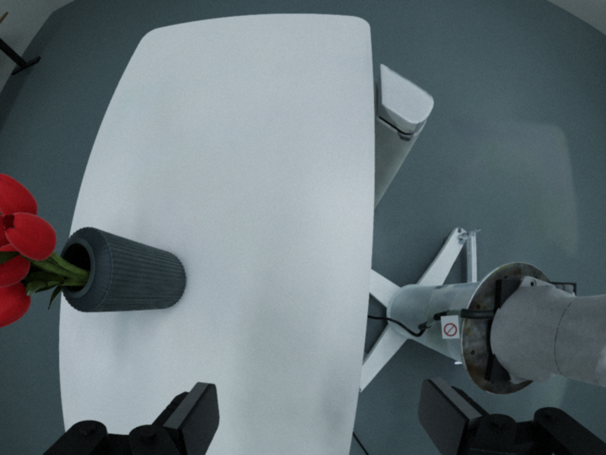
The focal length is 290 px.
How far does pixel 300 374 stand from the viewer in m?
0.39

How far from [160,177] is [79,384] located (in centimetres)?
45.3

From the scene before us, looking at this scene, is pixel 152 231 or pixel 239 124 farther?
pixel 239 124

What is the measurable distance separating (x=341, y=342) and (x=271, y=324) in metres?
0.10

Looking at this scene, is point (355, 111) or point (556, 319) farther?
point (355, 111)

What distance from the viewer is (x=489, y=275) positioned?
0.41 m

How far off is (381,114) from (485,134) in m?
1.09

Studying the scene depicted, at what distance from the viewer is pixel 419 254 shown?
1153 mm

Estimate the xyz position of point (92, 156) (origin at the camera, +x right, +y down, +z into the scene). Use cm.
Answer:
(-45.9, -15.4, 50.1)

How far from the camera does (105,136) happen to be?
0.51m

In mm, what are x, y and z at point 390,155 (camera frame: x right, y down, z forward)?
(211, -173, 663)

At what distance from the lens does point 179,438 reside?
6.5 cm

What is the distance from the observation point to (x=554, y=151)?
1216 mm

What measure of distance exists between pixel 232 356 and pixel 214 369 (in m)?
0.04

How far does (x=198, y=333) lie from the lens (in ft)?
1.35

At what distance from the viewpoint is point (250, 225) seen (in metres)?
0.44
